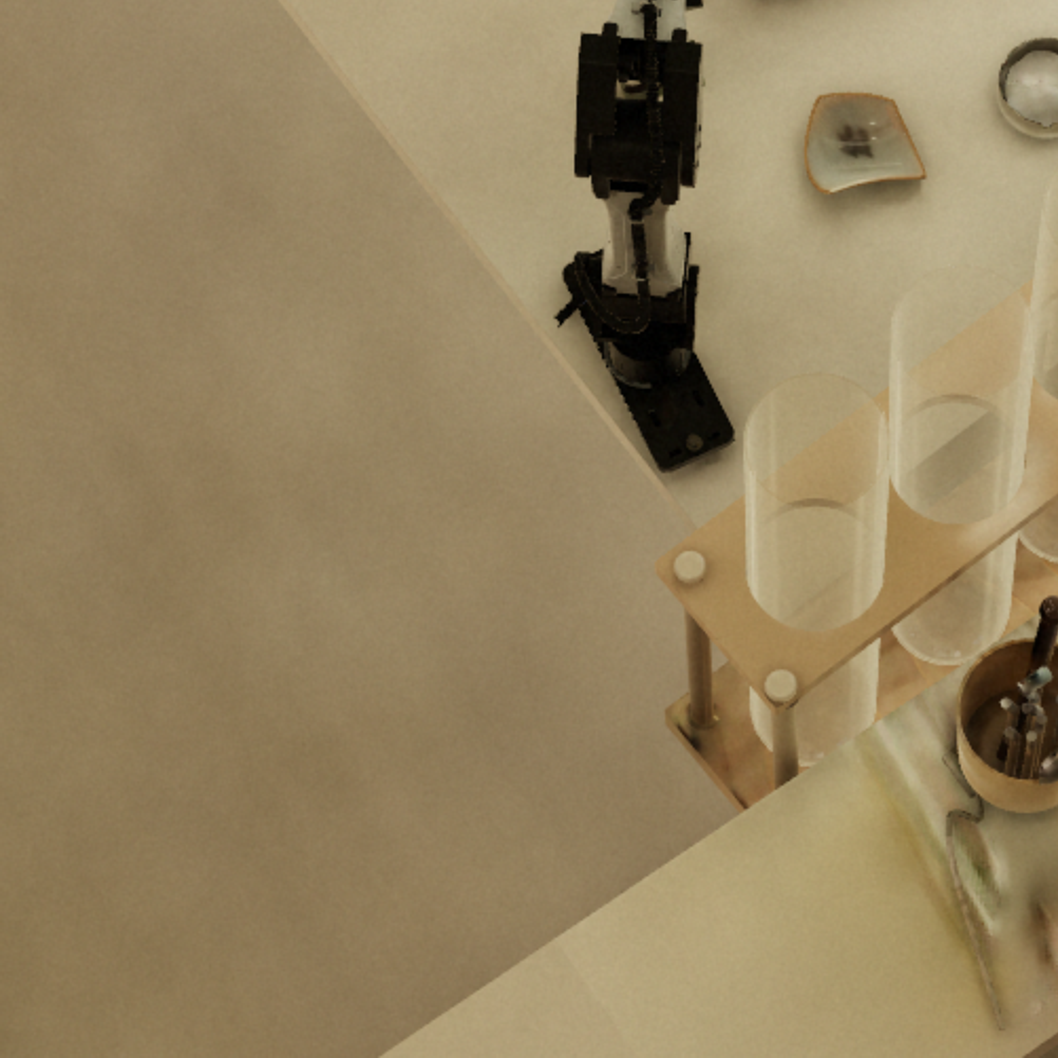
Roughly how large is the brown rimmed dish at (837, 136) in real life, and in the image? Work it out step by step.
Actual span ≈ 8.8 cm
Edge pixels: (804, 147), (908, 131)
Apparent span = sqrt((908 - 804)^2 + (147 - 131)^2) = 105 px
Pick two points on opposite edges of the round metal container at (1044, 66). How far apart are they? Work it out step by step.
Actual span ≈ 8.8 cm
Edge pixels: (1045, 38), (1045, 136)
Apparent span = 136 - 38 = 98 px
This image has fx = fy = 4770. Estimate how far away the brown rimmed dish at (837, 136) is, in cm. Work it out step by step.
Distance = focal length * actual span / apparent span = 4770 * 8.8 / 105 = 399.8 cm
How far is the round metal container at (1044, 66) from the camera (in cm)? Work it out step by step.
Distance = focal length * actual span / apparent span = 4770 * 8.8 / 98 = 428.3 cm
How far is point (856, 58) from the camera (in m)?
4.070
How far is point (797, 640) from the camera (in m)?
3.456
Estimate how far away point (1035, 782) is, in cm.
349.1
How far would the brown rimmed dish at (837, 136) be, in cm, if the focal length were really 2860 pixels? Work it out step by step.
Distance = focal length * actual span / apparent span = 2860 * 8.8 / 105 = 239.7 cm
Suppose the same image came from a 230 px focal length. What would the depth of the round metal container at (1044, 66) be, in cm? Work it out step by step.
Distance = focal length * actual span / apparent span = 230 * 8.8 / 98 = 20.7 cm
